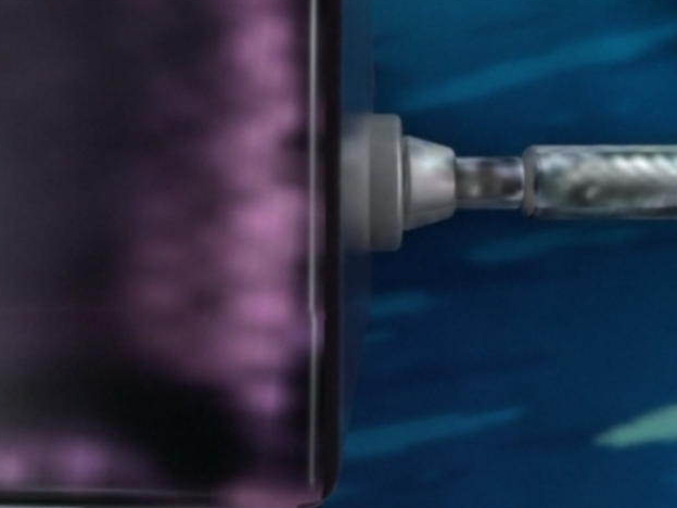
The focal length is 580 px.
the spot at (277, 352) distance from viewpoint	0.9 inches
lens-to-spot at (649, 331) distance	4.1 inches
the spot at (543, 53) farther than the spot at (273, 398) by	3.1 inches
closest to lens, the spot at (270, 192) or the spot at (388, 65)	The spot at (270, 192)
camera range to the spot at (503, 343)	4.1 inches
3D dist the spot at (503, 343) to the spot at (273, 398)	3.5 inches
